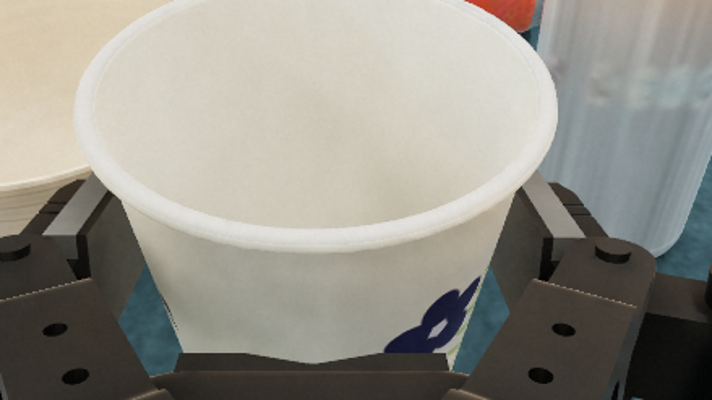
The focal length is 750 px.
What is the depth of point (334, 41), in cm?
16.0
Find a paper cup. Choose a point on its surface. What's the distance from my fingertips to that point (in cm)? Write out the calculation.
Where the fingertips would meet: at (319, 200), depth: about 15.2 cm
Paper cup: at (258, 162), depth: about 17.0 cm
Forward = object depth - fingertip depth = 17.0 - 15.2 = 1.8 cm
Right of the fingertips: about -1.5 cm
Down from the fingertips: about -0.7 cm
Straight-line distance = sqrt(forward^2 + right^2 + down^2) = sqrt(1.8^2 + (-1.5)^2 + (-0.7)^2) = 2.4 cm
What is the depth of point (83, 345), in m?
0.076
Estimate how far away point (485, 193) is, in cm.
10.1
